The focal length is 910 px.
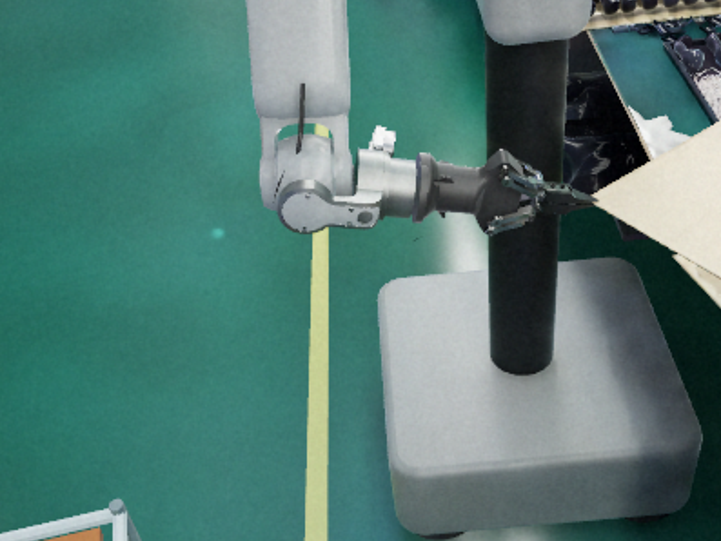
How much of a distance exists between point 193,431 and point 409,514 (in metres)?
0.627

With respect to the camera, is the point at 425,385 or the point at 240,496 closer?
the point at 425,385

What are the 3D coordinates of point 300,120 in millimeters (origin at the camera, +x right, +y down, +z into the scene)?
(-58, -146, 885)

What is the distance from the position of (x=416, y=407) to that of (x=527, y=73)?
0.710m

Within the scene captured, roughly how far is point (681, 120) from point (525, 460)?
657 millimetres

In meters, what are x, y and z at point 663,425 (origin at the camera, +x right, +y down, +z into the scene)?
(0.566, 0.290, 1.683)

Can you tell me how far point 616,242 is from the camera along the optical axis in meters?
2.487

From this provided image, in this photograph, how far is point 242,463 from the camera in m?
2.041

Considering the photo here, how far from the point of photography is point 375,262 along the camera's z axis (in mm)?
2532

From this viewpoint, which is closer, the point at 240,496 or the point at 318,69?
the point at 318,69

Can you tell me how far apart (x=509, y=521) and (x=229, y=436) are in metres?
0.697

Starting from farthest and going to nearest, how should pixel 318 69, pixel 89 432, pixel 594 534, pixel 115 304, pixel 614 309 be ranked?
pixel 115 304
pixel 89 432
pixel 614 309
pixel 594 534
pixel 318 69

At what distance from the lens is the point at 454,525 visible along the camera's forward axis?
176.5 centimetres

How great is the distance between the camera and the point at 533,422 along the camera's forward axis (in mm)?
1723

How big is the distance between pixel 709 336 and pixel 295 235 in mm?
1172

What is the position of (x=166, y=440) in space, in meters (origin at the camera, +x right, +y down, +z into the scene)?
(-0.457, 0.399, 2.118)

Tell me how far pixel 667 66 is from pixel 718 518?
0.898 metres

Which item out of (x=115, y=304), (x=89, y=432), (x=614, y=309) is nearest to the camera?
(x=614, y=309)

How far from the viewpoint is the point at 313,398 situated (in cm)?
216.8

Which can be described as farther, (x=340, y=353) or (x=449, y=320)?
(x=340, y=353)

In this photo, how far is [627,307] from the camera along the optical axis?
1931 millimetres

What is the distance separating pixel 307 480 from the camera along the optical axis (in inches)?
78.18

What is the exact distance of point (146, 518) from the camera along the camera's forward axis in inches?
76.98
